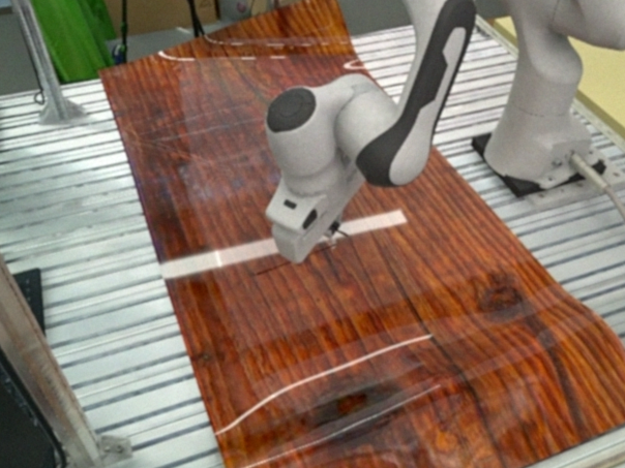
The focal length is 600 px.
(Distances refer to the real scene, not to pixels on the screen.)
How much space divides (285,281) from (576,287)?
49.1 cm

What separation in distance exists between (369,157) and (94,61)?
5.356ft

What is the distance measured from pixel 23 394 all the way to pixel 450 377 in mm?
542

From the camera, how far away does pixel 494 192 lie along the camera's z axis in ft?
3.828

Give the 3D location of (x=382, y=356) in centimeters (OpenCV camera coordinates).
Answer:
(10.5, 18.4, 90.7)

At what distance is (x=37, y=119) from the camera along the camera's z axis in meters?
1.302

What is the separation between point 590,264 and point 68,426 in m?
0.853

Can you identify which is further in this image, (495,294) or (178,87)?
(178,87)

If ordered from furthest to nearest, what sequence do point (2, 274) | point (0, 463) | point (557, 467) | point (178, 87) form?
point (178, 87)
point (557, 467)
point (0, 463)
point (2, 274)

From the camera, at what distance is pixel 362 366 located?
0.895 m

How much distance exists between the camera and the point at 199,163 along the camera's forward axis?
3.978 feet

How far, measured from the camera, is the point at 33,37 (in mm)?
1169

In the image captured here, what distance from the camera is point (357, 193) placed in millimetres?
1158

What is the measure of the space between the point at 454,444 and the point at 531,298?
31.1cm

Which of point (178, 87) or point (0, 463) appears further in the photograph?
point (178, 87)

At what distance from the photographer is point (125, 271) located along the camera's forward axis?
1023 mm

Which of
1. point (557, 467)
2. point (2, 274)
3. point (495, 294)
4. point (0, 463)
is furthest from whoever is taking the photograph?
point (495, 294)

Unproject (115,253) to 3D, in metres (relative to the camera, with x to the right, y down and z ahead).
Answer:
(-0.345, 0.034, 1.062)

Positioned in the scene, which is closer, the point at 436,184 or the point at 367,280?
the point at 367,280

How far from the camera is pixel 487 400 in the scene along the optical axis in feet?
2.734

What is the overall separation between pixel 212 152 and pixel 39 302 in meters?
0.453

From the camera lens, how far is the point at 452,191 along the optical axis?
116.5 centimetres

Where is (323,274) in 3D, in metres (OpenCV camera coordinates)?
(0.019, 0.068, 1.020)
